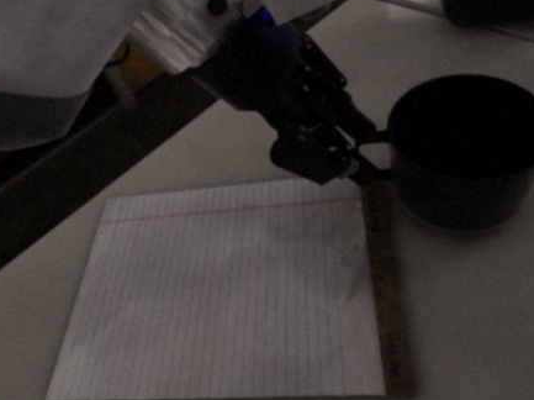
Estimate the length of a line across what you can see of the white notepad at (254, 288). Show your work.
Actual span ≈ 29.6 cm
Edge pixels: (79, 292), (399, 286)
Span in the image = √((399 - 79)² + (292 - 286)²) = 320 px
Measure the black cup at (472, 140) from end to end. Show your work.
Actual span ≈ 14.2 cm
Edge pixels: (404, 206), (526, 89)
Span in the image = √((526 - 404)² + (206 - 89)²) = 169 px
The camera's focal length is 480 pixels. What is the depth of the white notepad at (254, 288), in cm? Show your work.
Depth = focal length · actual span / span in the image = 480 · 29.6 / 320 = 44.4 cm
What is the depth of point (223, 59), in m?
0.314
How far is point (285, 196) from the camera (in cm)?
48.4
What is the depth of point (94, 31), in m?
0.200
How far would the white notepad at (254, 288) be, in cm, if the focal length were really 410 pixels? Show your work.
Depth = focal length · actual span / span in the image = 410 · 29.6 / 320 = 37.9 cm
